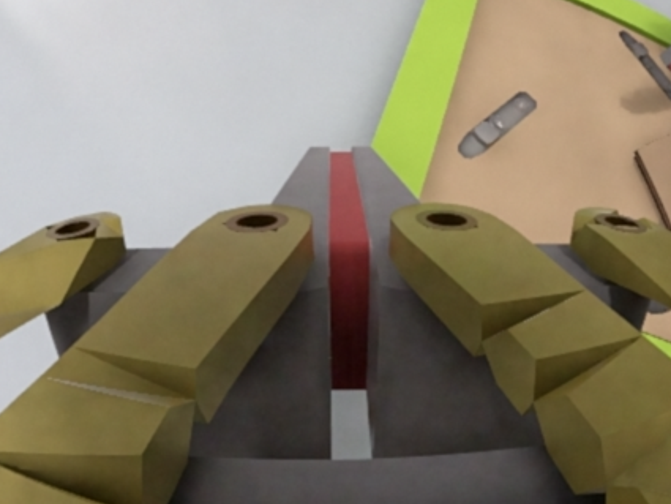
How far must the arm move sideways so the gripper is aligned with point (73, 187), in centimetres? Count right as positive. -9.8
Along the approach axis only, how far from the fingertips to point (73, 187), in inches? 2.1
